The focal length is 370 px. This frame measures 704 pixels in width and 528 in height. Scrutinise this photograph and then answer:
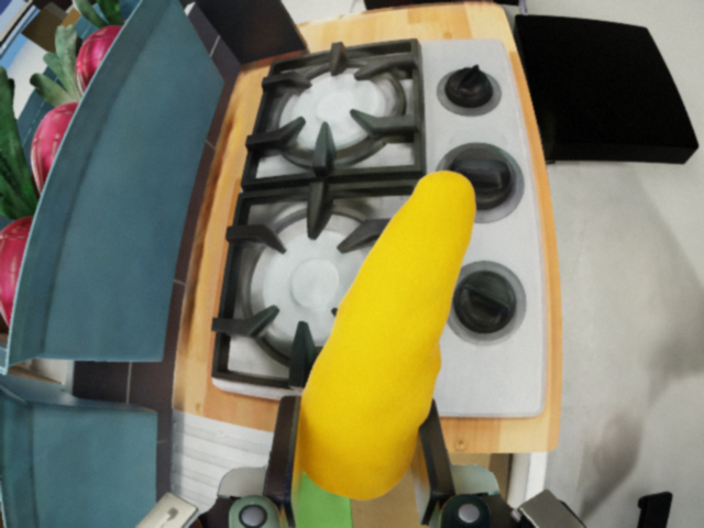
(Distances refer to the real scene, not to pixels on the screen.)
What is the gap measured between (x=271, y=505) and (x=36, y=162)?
0.658ft

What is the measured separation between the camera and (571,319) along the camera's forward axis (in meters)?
0.690

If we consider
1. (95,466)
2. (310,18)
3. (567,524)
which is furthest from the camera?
(310,18)

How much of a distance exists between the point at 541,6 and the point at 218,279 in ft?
4.526

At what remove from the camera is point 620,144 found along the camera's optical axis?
0.671m

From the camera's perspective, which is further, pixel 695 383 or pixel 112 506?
pixel 695 383

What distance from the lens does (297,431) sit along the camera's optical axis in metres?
0.095

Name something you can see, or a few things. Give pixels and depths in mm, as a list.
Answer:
- toy carrot (377, 395): 88 mm
- stove knob (486, 295): 184 mm

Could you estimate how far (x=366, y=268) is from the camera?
9.3 centimetres

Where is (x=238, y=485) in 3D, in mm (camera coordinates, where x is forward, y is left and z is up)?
(79, 29, -57)

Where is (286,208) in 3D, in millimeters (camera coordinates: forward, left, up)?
(258, 47, 40)

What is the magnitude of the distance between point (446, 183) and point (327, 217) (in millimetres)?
158

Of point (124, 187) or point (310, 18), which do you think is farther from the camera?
point (310, 18)

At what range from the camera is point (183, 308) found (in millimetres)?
276

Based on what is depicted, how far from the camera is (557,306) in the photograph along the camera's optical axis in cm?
20.2

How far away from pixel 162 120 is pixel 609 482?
961 mm

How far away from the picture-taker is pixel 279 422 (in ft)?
0.317

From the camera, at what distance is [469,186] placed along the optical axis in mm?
88
